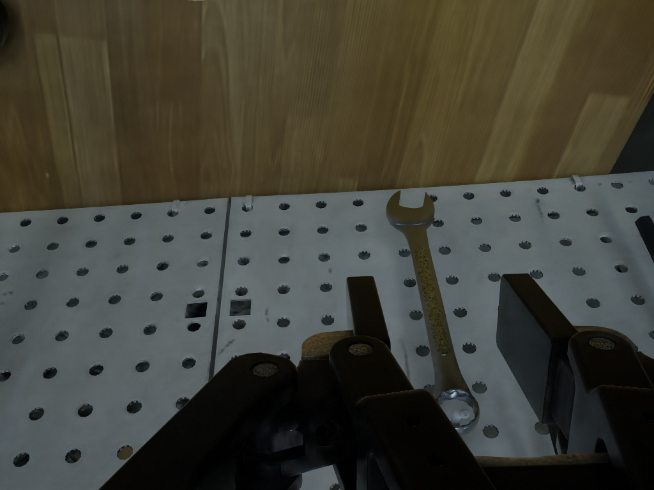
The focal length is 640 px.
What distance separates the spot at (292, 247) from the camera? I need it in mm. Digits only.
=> 409
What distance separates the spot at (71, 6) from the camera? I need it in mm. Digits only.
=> 354
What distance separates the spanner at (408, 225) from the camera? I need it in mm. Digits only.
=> 366
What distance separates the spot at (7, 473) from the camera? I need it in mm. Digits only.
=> 305
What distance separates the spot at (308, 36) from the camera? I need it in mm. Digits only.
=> 372
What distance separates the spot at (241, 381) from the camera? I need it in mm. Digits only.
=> 113
